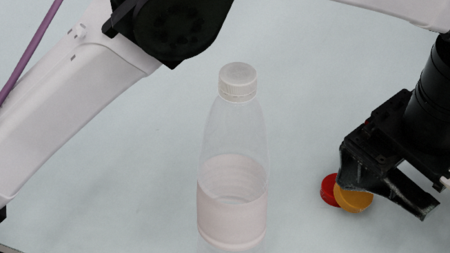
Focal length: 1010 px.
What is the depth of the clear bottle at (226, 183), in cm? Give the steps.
Physical size ~ 6.3 cm
Opposite edges: (197, 182), (268, 186)
Size in pixels = sqrt((268 - 197)**2 + (186 - 182)**2) = 71 px
Depth = focal length * physical size / size in pixels = 1010 * 6.3 / 71 = 89.6 cm
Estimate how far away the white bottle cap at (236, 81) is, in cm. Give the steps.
Physical size ~ 3.2 cm
Opposite edges: (217, 81), (257, 83)
Size in pixels = sqrt((257 - 217)**2 + (83 - 81)**2) = 40 px
Depth = focal length * physical size / size in pixels = 1010 * 3.2 / 40 = 80.8 cm
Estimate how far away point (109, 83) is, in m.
0.762
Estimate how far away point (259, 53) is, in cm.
122.0
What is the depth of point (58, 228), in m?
1.003
